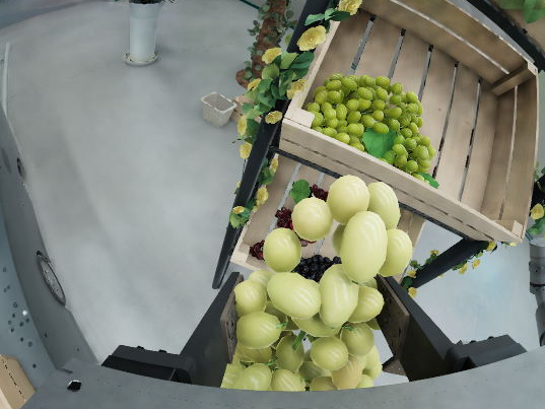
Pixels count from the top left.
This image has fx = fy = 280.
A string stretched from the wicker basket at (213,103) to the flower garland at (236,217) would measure 1.285 m.
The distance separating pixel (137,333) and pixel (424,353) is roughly 1.057 m.
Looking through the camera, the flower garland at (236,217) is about 0.610 m away.
